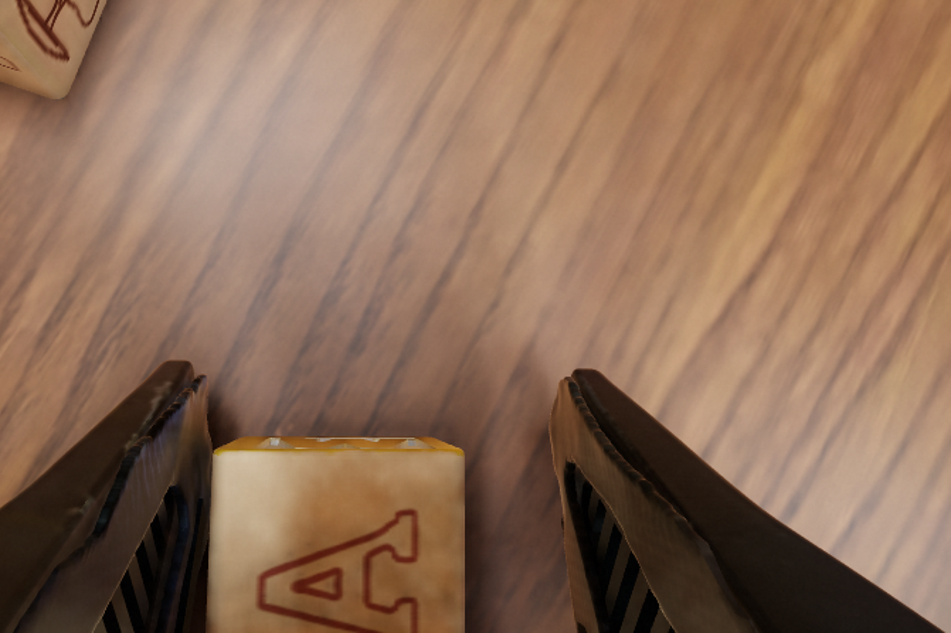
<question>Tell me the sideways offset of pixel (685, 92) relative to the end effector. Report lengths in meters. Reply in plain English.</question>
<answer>The lateral offset of pixel (685, 92) from the gripper fingertips is 0.052 m to the right.</answer>
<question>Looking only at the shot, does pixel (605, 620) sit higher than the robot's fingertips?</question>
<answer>No.</answer>
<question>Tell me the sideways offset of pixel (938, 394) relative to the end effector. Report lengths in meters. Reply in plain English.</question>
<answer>The lateral offset of pixel (938, 394) from the gripper fingertips is 0.092 m to the right.</answer>
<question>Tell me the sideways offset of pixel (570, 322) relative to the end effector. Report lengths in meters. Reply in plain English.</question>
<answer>The lateral offset of pixel (570, 322) from the gripper fingertips is 0.030 m to the right.</answer>
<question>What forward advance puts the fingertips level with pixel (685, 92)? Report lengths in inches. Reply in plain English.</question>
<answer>Along the tool axis, pixel (685, 92) sits beyond the tool tip by 2.1 in.</answer>
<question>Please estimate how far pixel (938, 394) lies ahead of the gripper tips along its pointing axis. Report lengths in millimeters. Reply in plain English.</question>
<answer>Ignoring sideways offset, pixel (938, 394) is ahead of the fingertips along the tool axis by 19 mm.</answer>
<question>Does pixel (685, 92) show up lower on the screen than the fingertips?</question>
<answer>No.</answer>
